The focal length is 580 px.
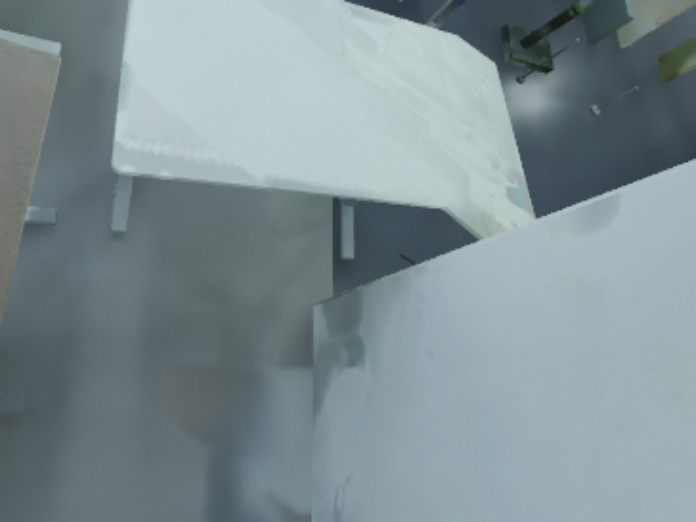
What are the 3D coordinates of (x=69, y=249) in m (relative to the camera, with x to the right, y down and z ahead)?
(-0.955, -0.047, 1.939)

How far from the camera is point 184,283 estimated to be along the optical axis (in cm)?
210.0

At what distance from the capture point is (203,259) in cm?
215.2

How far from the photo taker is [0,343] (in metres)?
1.796

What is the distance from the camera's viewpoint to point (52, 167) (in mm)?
1962

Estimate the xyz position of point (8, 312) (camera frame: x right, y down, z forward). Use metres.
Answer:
(-1.083, 0.155, 1.820)

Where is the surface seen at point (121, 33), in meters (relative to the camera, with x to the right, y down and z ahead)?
(-0.913, -0.910, 2.176)

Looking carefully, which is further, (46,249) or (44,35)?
(44,35)

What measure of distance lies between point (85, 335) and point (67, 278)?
0.199 meters

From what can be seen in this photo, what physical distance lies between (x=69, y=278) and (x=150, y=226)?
321mm

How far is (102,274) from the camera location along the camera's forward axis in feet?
6.476

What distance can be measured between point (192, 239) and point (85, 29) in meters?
0.925

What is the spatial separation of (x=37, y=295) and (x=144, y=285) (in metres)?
0.339

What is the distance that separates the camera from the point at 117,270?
200.0 centimetres

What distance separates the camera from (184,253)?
212.2 centimetres

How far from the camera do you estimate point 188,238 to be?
2.140 m

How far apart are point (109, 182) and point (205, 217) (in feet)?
1.205

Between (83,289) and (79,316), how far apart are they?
0.089m

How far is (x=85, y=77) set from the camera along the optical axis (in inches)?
81.69
